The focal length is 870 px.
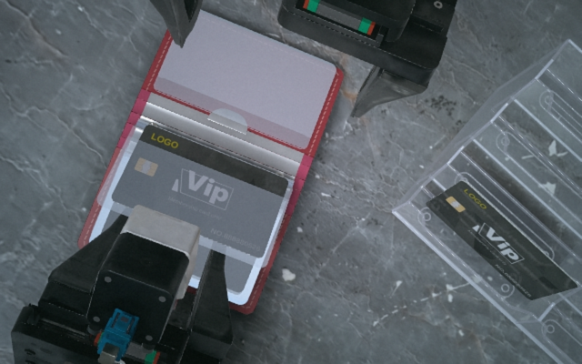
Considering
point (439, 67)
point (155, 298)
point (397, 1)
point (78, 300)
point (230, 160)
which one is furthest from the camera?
point (439, 67)

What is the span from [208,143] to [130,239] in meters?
0.157

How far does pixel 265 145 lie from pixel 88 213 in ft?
0.354

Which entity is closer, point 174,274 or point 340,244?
point 174,274

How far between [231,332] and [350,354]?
0.362ft

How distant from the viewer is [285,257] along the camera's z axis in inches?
20.06

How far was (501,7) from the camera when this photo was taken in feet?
1.800

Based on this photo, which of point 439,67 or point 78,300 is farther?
point 439,67

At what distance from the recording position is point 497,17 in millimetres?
547

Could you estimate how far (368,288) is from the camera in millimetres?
513

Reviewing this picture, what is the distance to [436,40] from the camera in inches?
14.74

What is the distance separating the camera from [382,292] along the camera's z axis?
1.686ft

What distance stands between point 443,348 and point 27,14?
0.312 meters

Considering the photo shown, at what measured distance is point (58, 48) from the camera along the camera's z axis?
0.510 metres

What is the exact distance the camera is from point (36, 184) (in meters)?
0.497

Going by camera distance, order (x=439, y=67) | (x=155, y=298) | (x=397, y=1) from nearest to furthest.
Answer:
1. (x=155, y=298)
2. (x=397, y=1)
3. (x=439, y=67)

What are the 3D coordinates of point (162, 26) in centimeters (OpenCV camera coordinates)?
(-7.6, -9.2, 51.9)

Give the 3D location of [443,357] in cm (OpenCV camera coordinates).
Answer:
(8.9, 10.3, 51.3)

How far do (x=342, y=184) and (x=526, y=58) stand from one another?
143 millimetres

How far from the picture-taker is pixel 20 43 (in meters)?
0.507

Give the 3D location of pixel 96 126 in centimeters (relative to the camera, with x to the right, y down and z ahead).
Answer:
(-11.2, -3.2, 50.6)

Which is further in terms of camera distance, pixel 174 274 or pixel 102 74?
pixel 102 74

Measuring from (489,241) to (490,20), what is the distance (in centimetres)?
14.3
